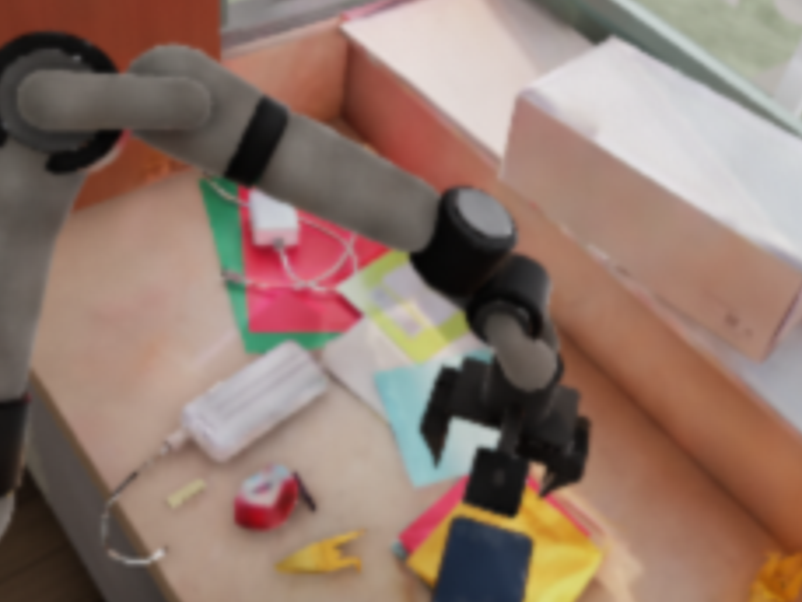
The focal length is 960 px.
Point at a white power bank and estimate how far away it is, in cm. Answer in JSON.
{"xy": [222, 428], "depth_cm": 97.7}
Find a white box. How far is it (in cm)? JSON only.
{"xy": [761, 194], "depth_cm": 93.6}
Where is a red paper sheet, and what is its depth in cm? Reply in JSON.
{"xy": [288, 306], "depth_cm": 113.6}
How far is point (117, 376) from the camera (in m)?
1.037
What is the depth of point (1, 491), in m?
0.602
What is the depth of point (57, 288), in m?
1.104
